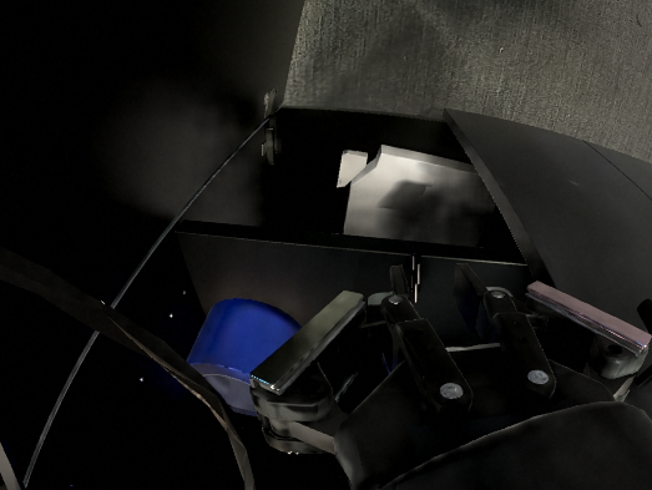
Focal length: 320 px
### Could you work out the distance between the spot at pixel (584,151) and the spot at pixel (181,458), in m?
0.729

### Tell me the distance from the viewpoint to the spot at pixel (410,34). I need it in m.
0.508

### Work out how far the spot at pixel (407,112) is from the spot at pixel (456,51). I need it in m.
0.169

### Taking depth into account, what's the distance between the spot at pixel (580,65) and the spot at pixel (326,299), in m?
0.721

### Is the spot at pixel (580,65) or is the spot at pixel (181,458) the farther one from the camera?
spot at pixel (580,65)

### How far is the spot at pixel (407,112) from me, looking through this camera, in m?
0.613

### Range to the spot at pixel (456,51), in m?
0.513

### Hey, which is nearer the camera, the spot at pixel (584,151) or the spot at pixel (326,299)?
spot at pixel (326,299)

